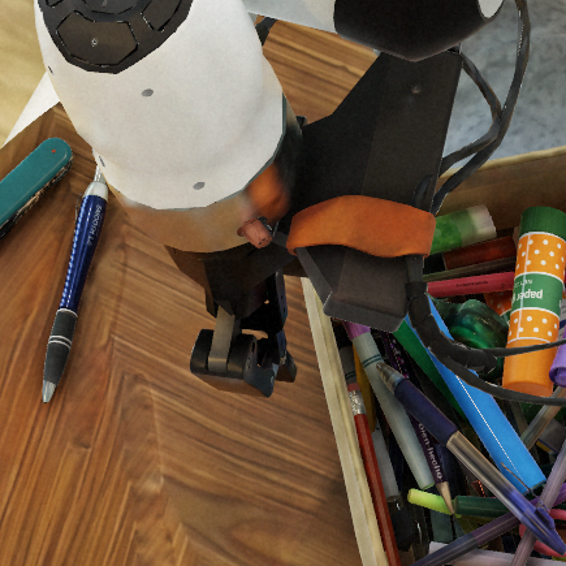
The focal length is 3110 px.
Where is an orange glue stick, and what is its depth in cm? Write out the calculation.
Position in the image: (526, 314)
Opposite edges: (515, 273), (564, 279)
Size in the image = √((564 - 515)² + (279 - 273)²) = 49 px
Actual size ≈ 2.6 cm
Distance = focal length × actual size / size in the image = 3110 × 2.6 / 49 = 165.0 cm
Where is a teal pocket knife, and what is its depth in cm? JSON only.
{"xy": [1, 206], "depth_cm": 173.1}
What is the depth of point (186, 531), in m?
1.689
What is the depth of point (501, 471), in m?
1.625
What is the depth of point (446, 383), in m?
1.636
